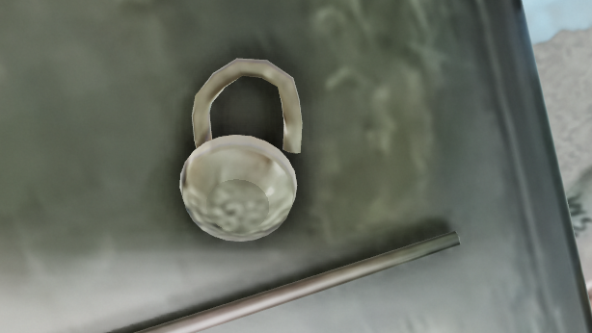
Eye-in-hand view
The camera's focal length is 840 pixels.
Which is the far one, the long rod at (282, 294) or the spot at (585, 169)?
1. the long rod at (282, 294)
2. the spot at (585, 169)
2
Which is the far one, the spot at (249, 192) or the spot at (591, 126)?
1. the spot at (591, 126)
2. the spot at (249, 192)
1
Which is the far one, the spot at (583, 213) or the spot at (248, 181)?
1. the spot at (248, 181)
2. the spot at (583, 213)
2
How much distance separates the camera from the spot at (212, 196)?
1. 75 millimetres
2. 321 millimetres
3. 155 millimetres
3
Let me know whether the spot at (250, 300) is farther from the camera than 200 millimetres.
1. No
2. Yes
1
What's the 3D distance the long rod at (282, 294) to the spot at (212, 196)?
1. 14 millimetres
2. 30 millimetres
2
